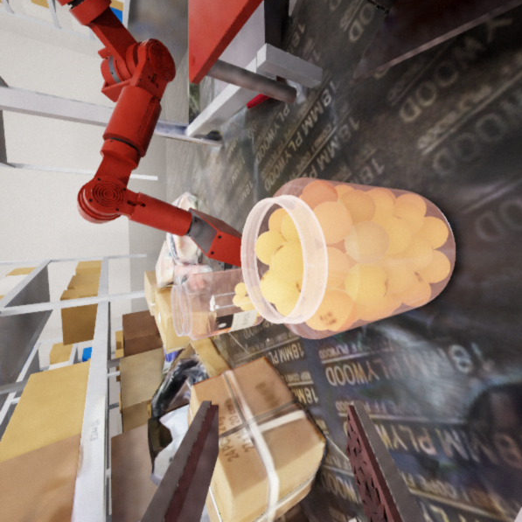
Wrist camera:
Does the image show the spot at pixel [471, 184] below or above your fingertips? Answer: Above.
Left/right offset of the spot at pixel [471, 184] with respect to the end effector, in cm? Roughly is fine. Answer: Right by 22 centimeters.
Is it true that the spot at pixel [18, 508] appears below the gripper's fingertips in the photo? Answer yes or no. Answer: Yes.
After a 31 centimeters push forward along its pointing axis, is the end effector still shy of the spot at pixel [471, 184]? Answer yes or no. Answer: No.
